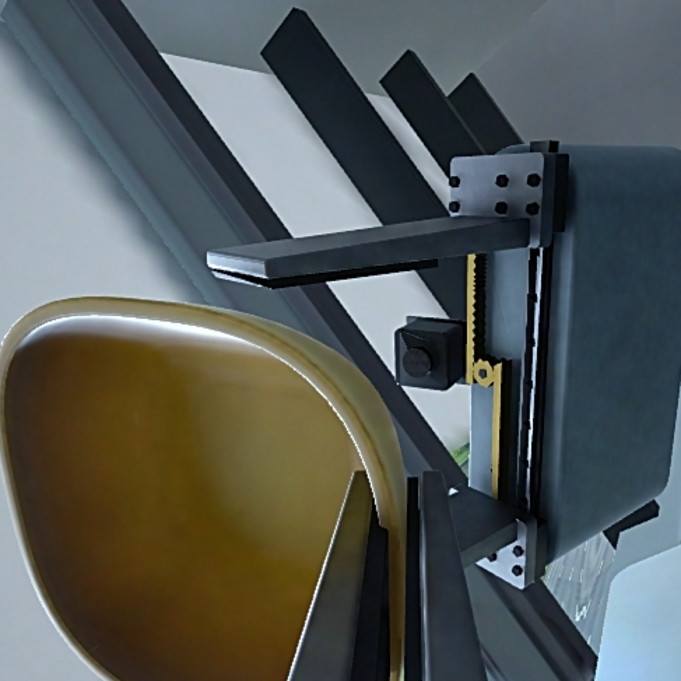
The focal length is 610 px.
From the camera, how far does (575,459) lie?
20.6 cm

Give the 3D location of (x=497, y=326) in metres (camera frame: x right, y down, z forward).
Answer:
(0.057, -0.005, 0.216)

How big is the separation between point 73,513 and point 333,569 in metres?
0.09

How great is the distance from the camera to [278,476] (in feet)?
0.47

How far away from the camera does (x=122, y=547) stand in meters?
0.16

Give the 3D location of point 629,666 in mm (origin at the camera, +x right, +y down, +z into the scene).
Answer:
(403, 454, 783)

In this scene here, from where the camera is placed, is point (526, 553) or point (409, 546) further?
point (526, 553)

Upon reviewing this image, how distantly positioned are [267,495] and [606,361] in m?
0.13

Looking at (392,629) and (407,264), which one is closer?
(392,629)

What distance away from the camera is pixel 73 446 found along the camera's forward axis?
147 millimetres

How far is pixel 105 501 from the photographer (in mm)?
153

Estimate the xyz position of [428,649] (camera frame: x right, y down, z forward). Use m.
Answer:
(0.010, 0.035, 0.067)

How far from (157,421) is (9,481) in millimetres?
32

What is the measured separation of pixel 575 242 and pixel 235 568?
0.449 feet

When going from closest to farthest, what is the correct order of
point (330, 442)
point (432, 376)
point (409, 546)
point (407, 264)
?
point (409, 546), point (330, 442), point (407, 264), point (432, 376)

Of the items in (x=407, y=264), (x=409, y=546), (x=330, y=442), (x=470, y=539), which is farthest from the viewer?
(x=470, y=539)

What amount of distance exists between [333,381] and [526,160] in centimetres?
11.9

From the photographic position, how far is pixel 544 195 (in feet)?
0.58

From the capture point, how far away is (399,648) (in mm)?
98

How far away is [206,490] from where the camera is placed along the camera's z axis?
156 millimetres

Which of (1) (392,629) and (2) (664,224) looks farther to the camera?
(2) (664,224)

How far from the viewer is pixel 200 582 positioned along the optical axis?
0.515ft

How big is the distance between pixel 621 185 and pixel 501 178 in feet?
0.14
